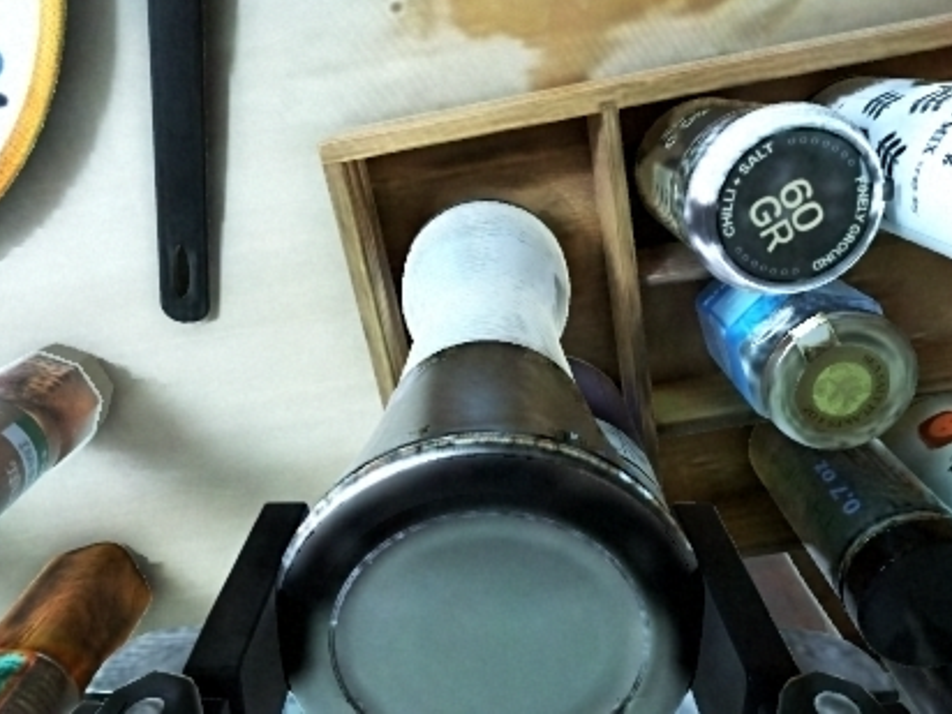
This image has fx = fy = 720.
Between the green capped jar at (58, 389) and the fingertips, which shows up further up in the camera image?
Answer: In the camera image, the green capped jar at (58, 389) appears further up.
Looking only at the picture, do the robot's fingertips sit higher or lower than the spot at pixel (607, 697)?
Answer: In the picture, the robot's fingertips appear higher than the spot at pixel (607, 697).
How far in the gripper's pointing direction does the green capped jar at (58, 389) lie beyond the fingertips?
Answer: 0.150 meters along the approach axis.
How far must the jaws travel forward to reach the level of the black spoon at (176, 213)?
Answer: It's 0.177 meters.
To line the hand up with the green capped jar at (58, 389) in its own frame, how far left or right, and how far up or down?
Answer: Move the gripper 0.170 meters to the left and 0.045 meters down.
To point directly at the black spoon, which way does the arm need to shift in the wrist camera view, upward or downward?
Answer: Up, in its own frame.
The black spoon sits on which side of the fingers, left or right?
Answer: Left, that's it.
